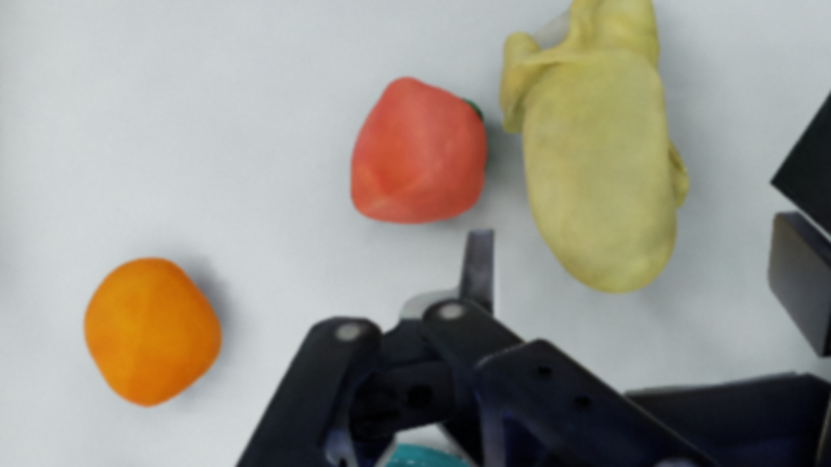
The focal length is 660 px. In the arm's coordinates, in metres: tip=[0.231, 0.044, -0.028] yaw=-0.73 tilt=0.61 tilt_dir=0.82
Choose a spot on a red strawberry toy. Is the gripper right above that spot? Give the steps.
Red strawberry toy: at (394, 161)
Where the gripper would land: (618, 257)
Error right in the image ≈ -0.069 m
Error up in the image ≈ 0.039 m
Image right, in the arm's axes = (cos(yaw), sin(yaw)) = (cos(-0.73), sin(-0.73)) = (0.745, -0.667)
Image up, in the arm's axes = (-sin(yaw), cos(yaw)) = (0.667, 0.745)
Move = error right × image right + error up × image up = -0.069 × (0.745, -0.667) + 0.039 × (0.667, 0.745) = (-0.025, 0.075) m
New position = tip + move = (0.231, 0.044) + (-0.025, 0.075) = (0.206, 0.119) m
Distance to move = √((-0.025)² + 0.075²) = 0.079 m
Lined up (within 0.02 m)? 0.079 ≥ 0.02, so no
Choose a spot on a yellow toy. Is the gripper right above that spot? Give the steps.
Yellow toy: at (625, 224)
Where the gripper would land: (618, 257)
Error right in the image ≈ 0.003 m
Error up in the image ≈ 0.009 m
Image right, in the arm's axes = (cos(yaw), sin(yaw)) = (cos(-0.73), sin(-0.73)) = (0.745, -0.667)
Image up, in the arm's axes = (-sin(yaw), cos(yaw)) = (0.667, 0.745)
Move = error right × image right + error up × image up = 0.003 × (0.745, -0.667) + 0.009 × (0.667, 0.745) = (0.008, 0.005) m
New position = tip + move = (0.231, 0.044) + (0.008, 0.005) = (0.239, 0.049) m
Distance to move = √(0.008² + 0.005²) = 0.009 m
Lined up (within 0.02 m)? 0.009 < 0.02, so yes
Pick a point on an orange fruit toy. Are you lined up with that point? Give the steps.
Orange fruit toy: at (153, 311)
Where the gripper would land: (618, 257)
Error right in the image ≈ -0.164 m
Error up in the image ≈ -0.011 m
Image right, in the arm's axes = (cos(yaw), sin(yaw)) = (cos(-0.73), sin(-0.73)) = (0.745, -0.667)
Image up, in the arm's axes = (-sin(yaw), cos(yaw)) = (0.667, 0.745)
Move = error right × image right + error up × image up = -0.164 × (0.745, -0.667) + (-0.011) × (0.667, 0.745) = (-0.130, 0.101) m
New position = tip + move = (0.231, 0.044) + (-0.130, 0.101) = (0.101, 0.145) m
Distance to move = √((-0.130)² + 0.101²) = 0.165 m
Lined up (within 0.02 m)? 0.165 ≥ 0.02, so no
